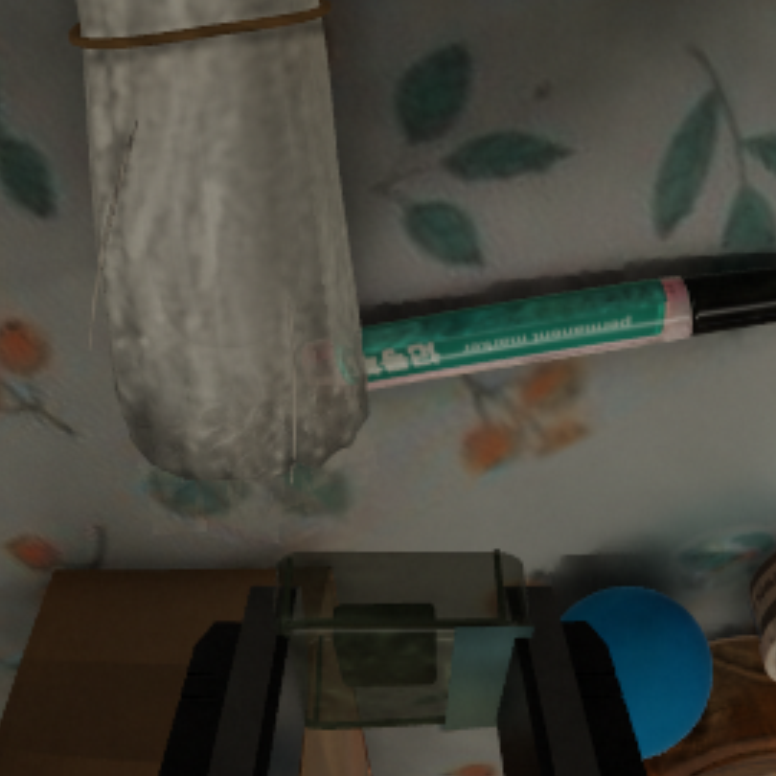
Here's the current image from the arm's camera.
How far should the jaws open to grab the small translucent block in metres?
0.029 meters

